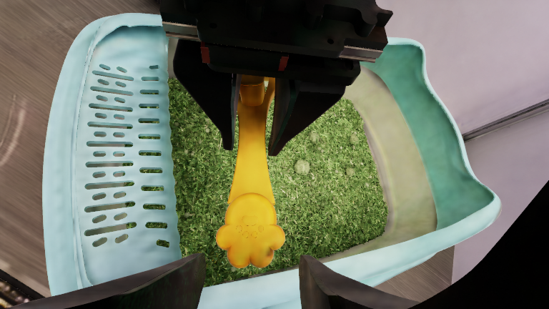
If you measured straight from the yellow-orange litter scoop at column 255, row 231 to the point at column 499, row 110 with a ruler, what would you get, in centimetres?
75.7
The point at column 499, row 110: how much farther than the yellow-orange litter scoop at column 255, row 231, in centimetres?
46.7
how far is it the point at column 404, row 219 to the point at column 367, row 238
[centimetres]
7.7
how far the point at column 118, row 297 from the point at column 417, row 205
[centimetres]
43.5
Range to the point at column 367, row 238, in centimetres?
38.2
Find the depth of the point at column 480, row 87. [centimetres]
59.0
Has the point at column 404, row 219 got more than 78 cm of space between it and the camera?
No.
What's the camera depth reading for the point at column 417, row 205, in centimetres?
39.2
